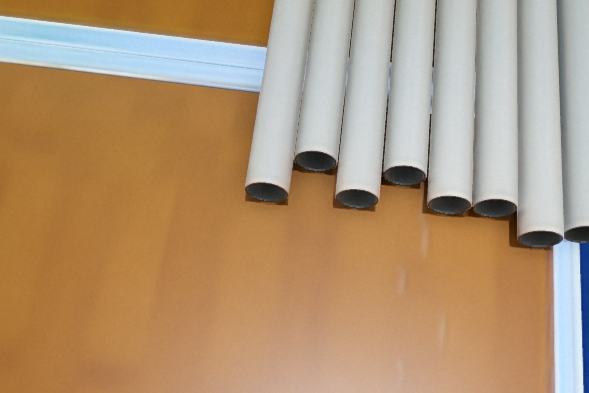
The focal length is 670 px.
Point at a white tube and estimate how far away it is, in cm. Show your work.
Pixel: (414, 153)
Opposite edges: (392, 61), (431, 64)
Apparent span = sqrt((431 - 392)**2 + (64 - 61)**2) = 39 px
Physical span ~ 1.5 cm
Depth = focal length * physical span / apparent span = 670 * 1.5 / 39 = 25.8 cm
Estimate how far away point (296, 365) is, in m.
0.228
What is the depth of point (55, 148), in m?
0.253
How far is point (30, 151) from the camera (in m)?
0.252
